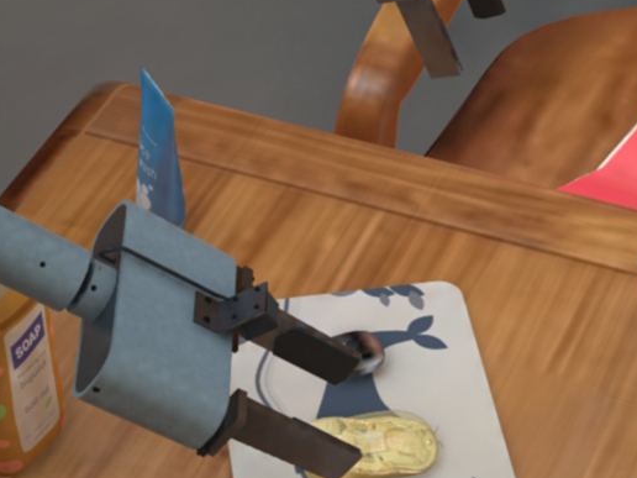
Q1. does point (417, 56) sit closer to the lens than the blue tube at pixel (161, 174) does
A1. No

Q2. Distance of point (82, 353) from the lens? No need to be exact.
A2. About 1.3 m.

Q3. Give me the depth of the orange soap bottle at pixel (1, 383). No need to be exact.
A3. Roughly 1.6 m.

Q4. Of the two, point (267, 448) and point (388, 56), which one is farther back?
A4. That's point (388, 56).

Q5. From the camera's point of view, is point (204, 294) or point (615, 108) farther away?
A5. Point (615, 108) is further.

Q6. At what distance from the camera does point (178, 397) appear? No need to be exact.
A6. 1.3 m from the camera.

